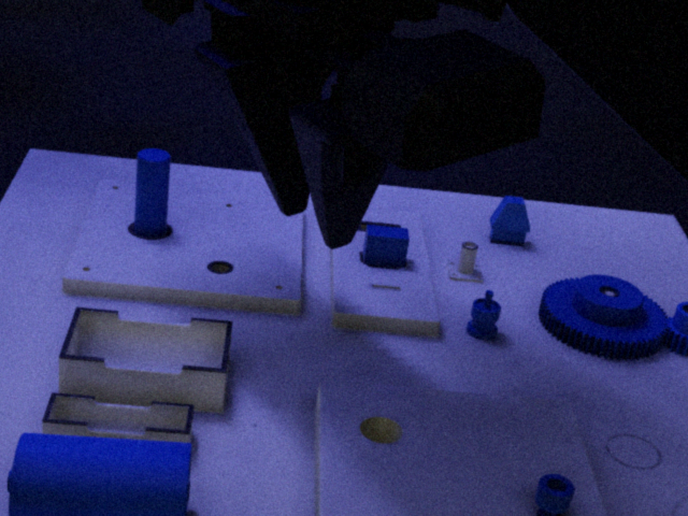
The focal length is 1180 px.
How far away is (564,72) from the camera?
94.6 cm

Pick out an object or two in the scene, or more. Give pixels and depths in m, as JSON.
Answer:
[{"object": "small blue cylinder", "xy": [553, 490], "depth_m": 0.421}, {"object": "blue peg", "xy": [152, 194], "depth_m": 0.574}]

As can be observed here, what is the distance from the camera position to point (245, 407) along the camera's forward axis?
0.484 metres

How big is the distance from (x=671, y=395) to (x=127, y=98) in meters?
0.421

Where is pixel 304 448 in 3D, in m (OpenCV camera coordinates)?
(-0.015, 0.075, 0.464)

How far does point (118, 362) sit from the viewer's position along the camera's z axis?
0.497m

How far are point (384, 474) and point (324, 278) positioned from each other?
0.171 metres

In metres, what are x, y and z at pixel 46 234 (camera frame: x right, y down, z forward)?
(-0.149, -0.012, 0.593)

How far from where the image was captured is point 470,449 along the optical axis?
0.452m

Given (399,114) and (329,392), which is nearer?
(399,114)

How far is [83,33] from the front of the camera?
0.886 meters

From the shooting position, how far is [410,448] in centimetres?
44.8

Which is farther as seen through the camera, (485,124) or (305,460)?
(305,460)

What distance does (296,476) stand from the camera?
1.471 feet

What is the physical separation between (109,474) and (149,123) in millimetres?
395

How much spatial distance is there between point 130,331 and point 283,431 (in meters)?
0.081

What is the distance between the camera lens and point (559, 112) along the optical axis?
2.823ft

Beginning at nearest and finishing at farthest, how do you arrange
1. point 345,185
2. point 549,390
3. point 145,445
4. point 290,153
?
point 145,445
point 345,185
point 290,153
point 549,390
